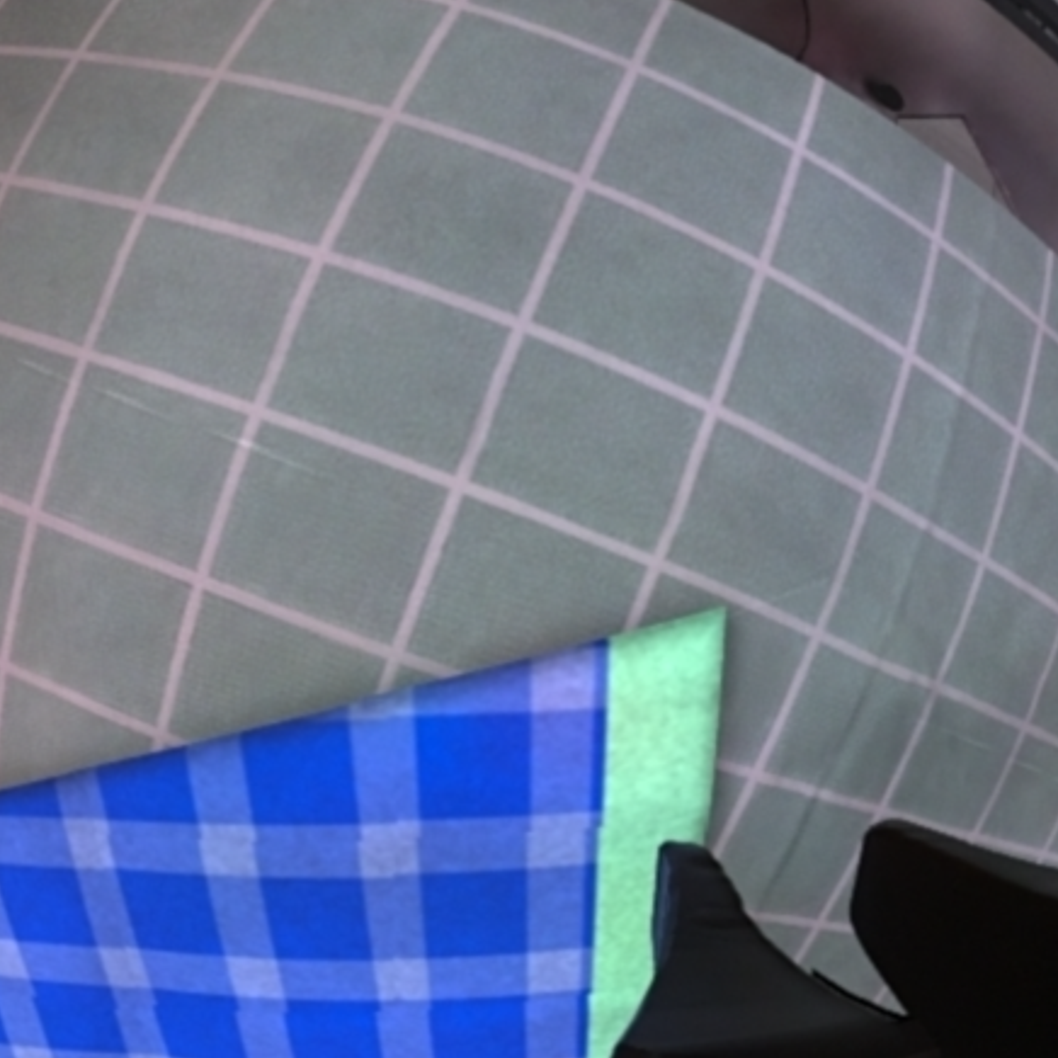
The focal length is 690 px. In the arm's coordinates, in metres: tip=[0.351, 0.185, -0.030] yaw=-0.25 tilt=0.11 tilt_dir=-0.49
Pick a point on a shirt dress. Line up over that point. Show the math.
Shirt dress: at (178, 1037)
Going straight down, the gripper lands at: (685, 770)
Gap right in the picture ≈ -0.138 m
Gap up in the picture ≈ -0.084 m
Picture right, in the arm's axes = (cos(yaw), sin(yaw)) = (cos(-0.25), sin(-0.25)) = (0.969, -0.247)
Picture up, in the arm's axes = (-sin(yaw), cos(yaw)) = (0.247, 0.969)
Move = gap right × picture right + gap up × picture up = -0.138 × (0.969, -0.247) + (-0.084) × (0.247, 0.969) = (-0.154, -0.047) m
Goal = tip + move = (0.351, 0.185) + (-0.154, -0.047) = (0.197, 0.138) m
Length of the move = √((-0.154)² + (-0.047)²) = 0.161 m
Already lined up (within 0.02 m)? 0.161 ≥ 0.02, so no
